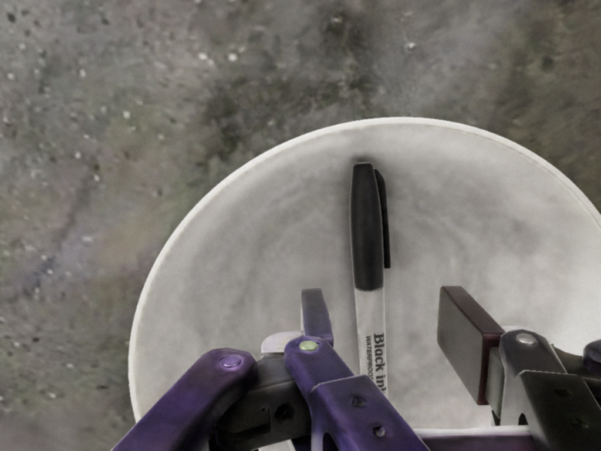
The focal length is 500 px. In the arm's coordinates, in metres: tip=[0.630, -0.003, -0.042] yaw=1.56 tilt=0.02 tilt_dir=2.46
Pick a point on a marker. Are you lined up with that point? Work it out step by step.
Marker: at (370, 330)
Going straight down, the gripper lands at: (362, 280)
Offset right in the picture ≈ 0.003 m
Offset up in the picture ≈ -0.022 m
Picture right, in the arm's axes = (cos(yaw), sin(yaw)) = (cos(1.56), sin(1.56)) = (0.011, 1.000)
Picture up, in the arm's axes = (-sin(yaw), cos(yaw)) = (-1.000, 0.011)
Move = offset right · picture right + offset up · picture up = 0.003 · (0.011, 1.000) + (-0.022) · (-1.000, 0.011) = (0.022, 0.003) m
Target = tip + move = (0.630, -0.003) + (0.022, 0.003) = (0.652, 0.000) m
Length of the move = √(0.022² + 0.003²) = 0.022 m
Lined up (within 0.02 m)? 0.022 ≥ 0.02, so no
